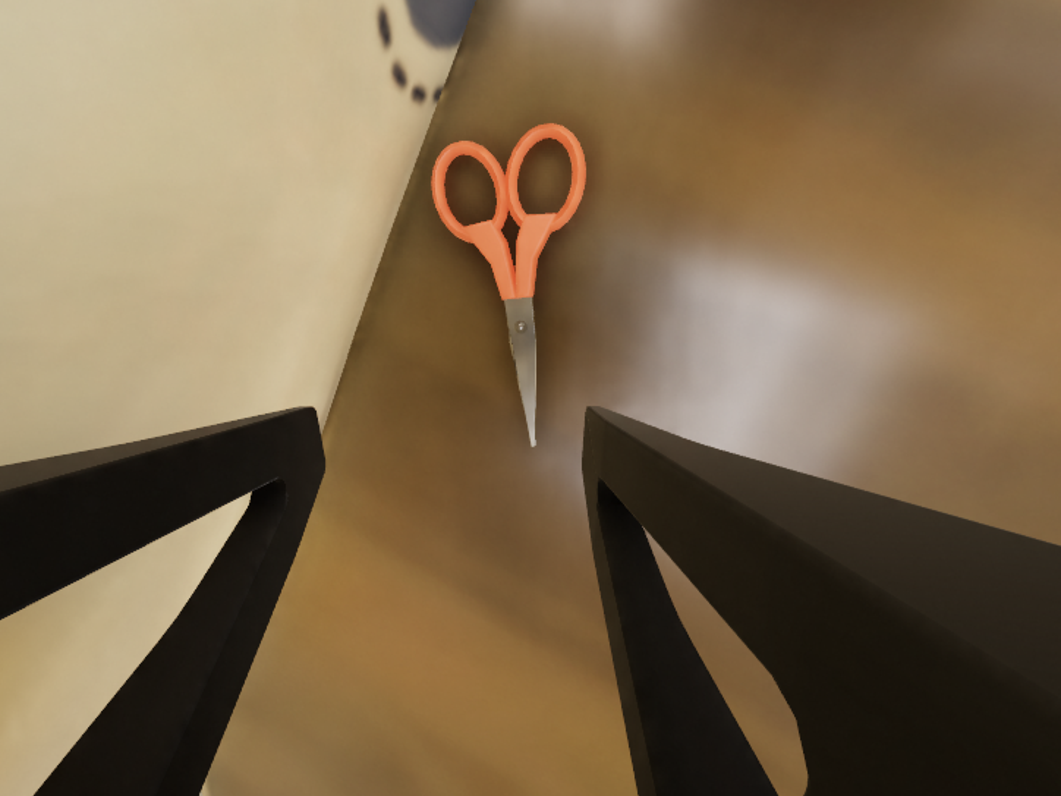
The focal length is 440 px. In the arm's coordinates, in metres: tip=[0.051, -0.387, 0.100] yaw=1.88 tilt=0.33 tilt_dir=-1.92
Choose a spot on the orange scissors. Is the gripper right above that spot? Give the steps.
Orange scissors: at (493, 241)
Going straight down, the gripper lands at: (521, 372)
Offset right in the picture ~ -0.008 m
Offset up in the picture ~ 0.040 m
Picture right, in the arm's axes = (cos(yaw), sin(yaw)) = (cos(1.88), sin(1.88)) = (-0.304, 0.953)
Picture up, in the arm's axes = (-sin(yaw), cos(yaw)) = (-0.953, -0.304)
Move = offset right * picture right + offset up * picture up = -0.008 * (-0.304, 0.953) + 0.040 * (-0.953, -0.304) = (-0.036, -0.020) m
New position = tip + move = (0.051, -0.387) + (-0.036, -0.020) = (0.015, -0.407) m
Length of the move = sqrt((-0.036)**2 + (-0.020)**2) = 0.041 m
Lined up (within 0.02 m)? 0.041 >= 0.02, so no
